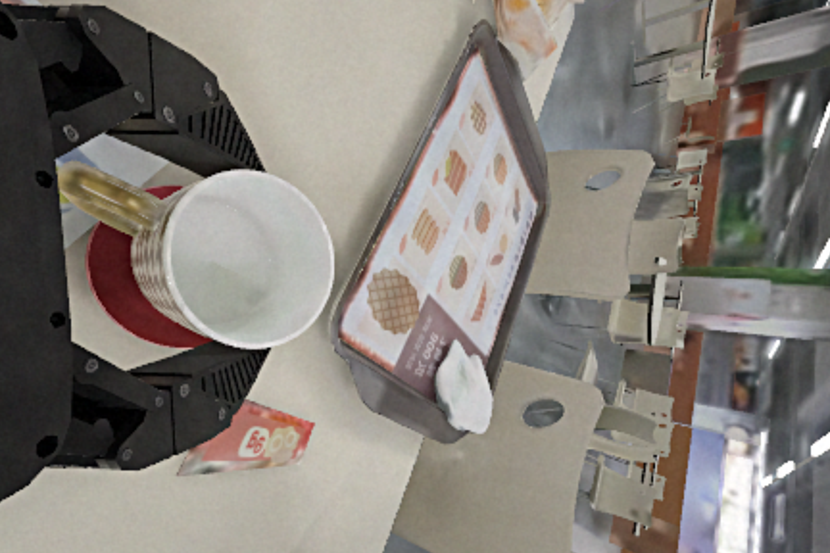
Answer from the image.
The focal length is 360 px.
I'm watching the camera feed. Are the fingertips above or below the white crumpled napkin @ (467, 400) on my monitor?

Above.

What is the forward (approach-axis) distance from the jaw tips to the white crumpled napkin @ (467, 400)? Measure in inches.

About 7.4 inches.

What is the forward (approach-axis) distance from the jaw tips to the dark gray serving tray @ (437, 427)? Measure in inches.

About 6.7 inches.

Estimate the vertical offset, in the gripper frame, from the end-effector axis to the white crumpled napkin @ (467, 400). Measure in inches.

5.7 inches down.

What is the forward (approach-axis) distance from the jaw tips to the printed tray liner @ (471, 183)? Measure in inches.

About 9.5 inches.

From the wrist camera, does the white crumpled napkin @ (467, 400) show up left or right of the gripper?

Right.

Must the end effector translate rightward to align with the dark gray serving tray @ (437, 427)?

Yes.

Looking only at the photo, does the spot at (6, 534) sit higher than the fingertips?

No.

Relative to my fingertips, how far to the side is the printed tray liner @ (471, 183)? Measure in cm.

14.7 centimeters to the right.

